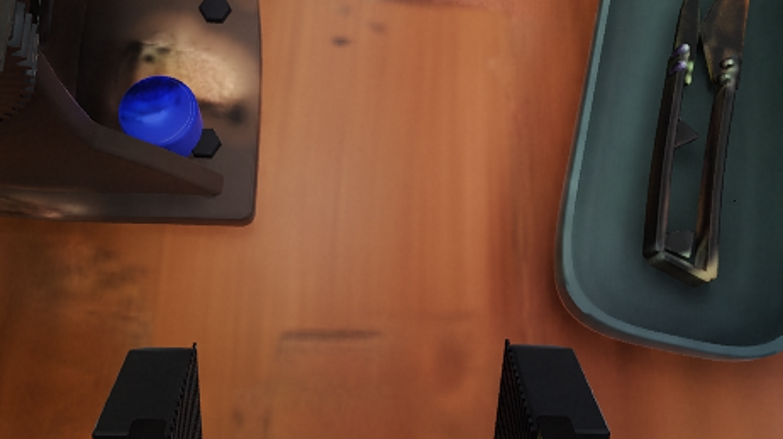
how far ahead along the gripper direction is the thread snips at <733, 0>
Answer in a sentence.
Depth-wise, along the approach, the thread snips at <733, 0> lies in front of the fingers by 17 centimetres.

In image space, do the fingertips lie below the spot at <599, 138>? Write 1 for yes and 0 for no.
1.

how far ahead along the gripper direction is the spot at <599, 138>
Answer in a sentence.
Depth-wise, along the approach, the spot at <599, 138> lies in front of the fingers by 14 centimetres.

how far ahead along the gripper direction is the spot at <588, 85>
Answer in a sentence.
Depth-wise, along the approach, the spot at <588, 85> lies in front of the fingers by 14 centimetres.

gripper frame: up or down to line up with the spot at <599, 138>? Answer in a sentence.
In gripper coordinates, the vertical direction toward the spot at <599, 138> is down.

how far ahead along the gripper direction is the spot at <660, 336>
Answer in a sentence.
Depth-wise, along the approach, the spot at <660, 336> lies in front of the fingers by 9 centimetres.

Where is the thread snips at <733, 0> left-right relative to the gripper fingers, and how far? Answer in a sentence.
Compared with the fingertips, the thread snips at <733, 0> sits off to the side by 12 centimetres to the right.

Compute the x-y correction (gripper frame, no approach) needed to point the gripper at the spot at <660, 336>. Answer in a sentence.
The in-plane displacement from the gripper axis to the spot at <660, 336> amounts to 8 centimetres to the right and 5 centimetres down.

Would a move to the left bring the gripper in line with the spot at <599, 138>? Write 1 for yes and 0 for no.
0

